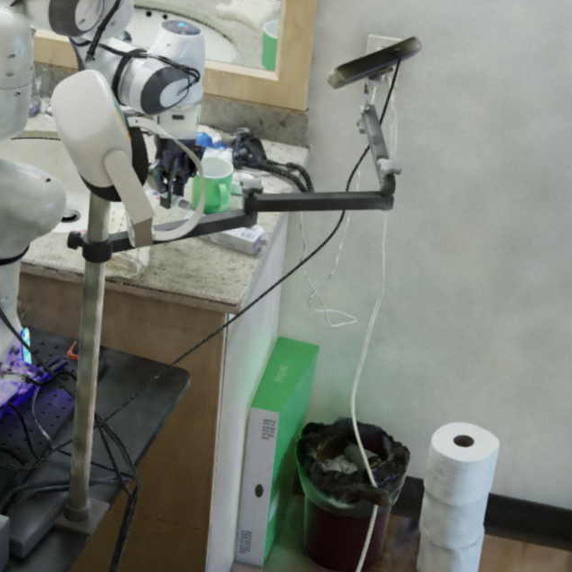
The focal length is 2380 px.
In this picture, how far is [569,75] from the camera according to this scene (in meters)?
4.419

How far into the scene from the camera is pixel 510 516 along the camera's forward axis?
16.407 feet

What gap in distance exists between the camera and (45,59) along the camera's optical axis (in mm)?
4632

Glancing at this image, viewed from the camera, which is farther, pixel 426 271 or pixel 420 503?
pixel 420 503

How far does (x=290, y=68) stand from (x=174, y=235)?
1.144 m

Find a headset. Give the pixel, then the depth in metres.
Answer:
(75,106), 3.288 metres

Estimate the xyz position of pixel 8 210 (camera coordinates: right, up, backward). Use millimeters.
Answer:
(-429, 117, -3691)

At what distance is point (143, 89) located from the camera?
13.044ft

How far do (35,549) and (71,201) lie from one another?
114.8cm

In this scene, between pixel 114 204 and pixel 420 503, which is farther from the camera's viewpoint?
pixel 420 503

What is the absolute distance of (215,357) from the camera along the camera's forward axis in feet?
13.991

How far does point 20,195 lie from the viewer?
368.6cm

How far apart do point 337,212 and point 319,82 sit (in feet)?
0.939

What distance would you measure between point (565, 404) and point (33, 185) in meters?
1.530

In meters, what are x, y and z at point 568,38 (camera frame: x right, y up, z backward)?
(0.519, 0.455, -4.379)

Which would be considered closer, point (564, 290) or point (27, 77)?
point (27, 77)

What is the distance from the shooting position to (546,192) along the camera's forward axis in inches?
179.70

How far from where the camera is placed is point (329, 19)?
14.661 ft

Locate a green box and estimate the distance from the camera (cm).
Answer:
[285, 376], 473.5 cm
